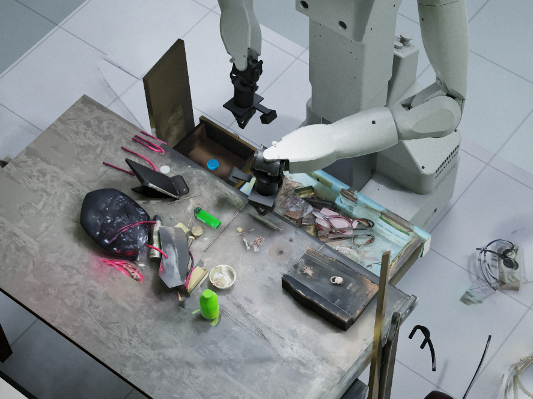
- the black bag at (112, 205) width estimate: 0.18 metres
- the black rectangular slab at (311, 297) real-world length: 0.22 metres
